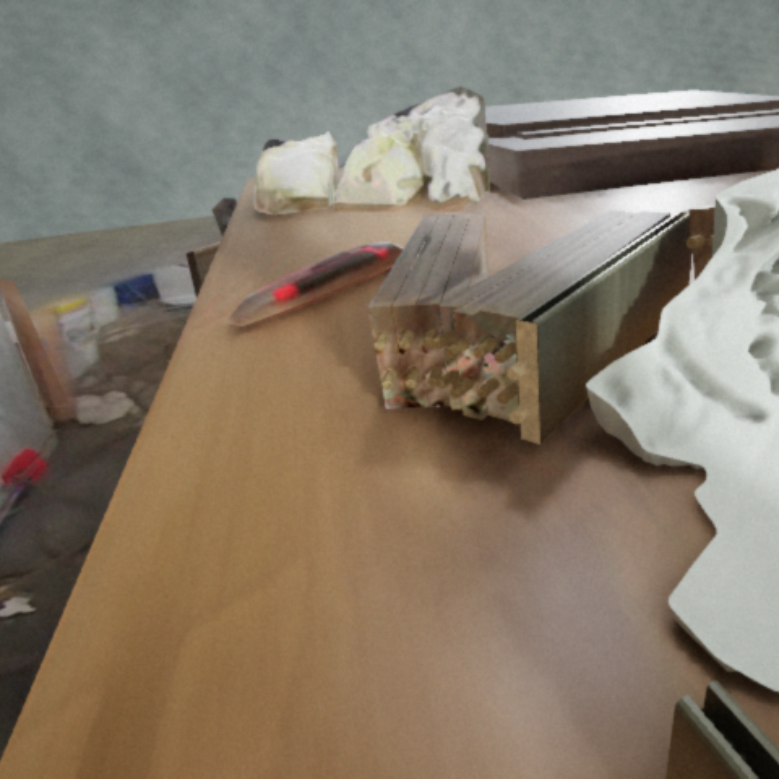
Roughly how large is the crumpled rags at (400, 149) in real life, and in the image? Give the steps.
Actual size ≈ 17.9 cm
Endpoints: (352, 149), (488, 149)
Size in the image = 488 - 352 = 136 px
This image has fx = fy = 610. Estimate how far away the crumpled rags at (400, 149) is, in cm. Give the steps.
Distance = focal length * actual size / size in the image = 610 * 17.9 / 136 = 80.3 cm
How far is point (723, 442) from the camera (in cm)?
26.7
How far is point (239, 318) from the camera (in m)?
0.439
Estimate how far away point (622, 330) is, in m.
0.340
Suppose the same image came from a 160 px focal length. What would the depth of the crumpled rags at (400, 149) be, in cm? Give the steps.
Distance = focal length * actual size / size in the image = 160 * 17.9 / 136 = 21.1 cm
